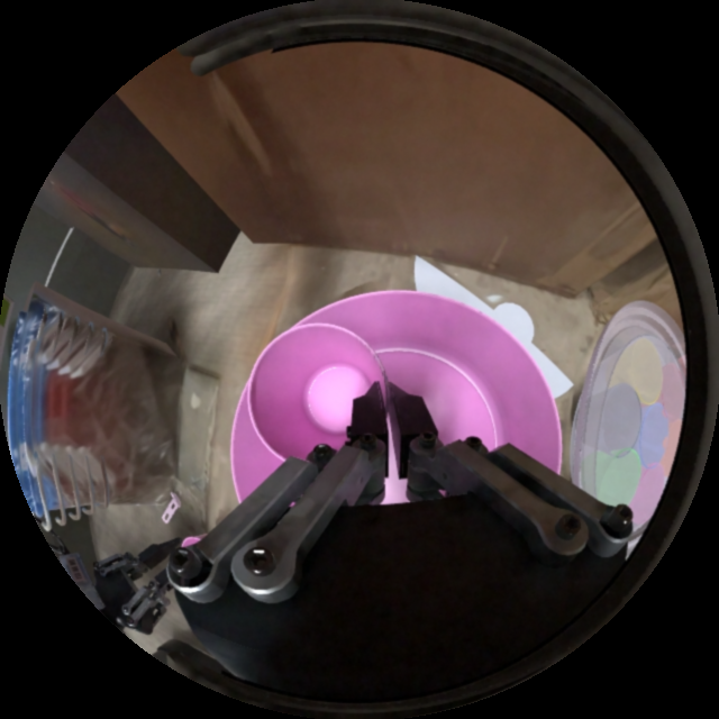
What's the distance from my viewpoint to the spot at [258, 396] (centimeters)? 14
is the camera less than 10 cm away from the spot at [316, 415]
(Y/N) N
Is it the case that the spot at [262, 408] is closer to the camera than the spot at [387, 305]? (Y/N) Y
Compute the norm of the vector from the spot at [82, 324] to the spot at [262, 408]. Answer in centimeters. 24
